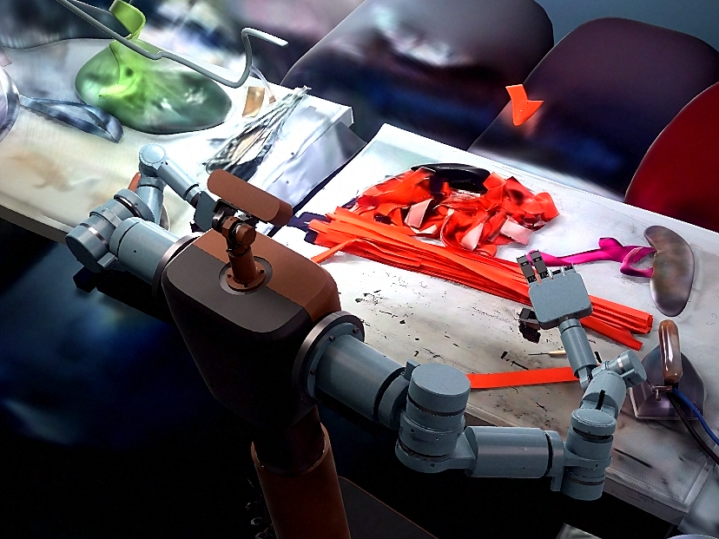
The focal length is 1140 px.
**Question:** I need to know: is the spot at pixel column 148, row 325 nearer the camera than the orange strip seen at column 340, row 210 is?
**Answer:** no

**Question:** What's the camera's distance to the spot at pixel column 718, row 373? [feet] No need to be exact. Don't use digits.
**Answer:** eight feet

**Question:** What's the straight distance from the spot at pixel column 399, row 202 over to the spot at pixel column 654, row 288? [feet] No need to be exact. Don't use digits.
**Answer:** two feet

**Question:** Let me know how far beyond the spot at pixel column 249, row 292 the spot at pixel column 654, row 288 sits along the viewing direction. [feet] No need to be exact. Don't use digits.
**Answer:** two feet

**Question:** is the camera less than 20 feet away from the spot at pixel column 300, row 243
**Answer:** yes

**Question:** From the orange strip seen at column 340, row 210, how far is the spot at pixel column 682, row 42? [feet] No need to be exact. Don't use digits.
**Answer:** four feet

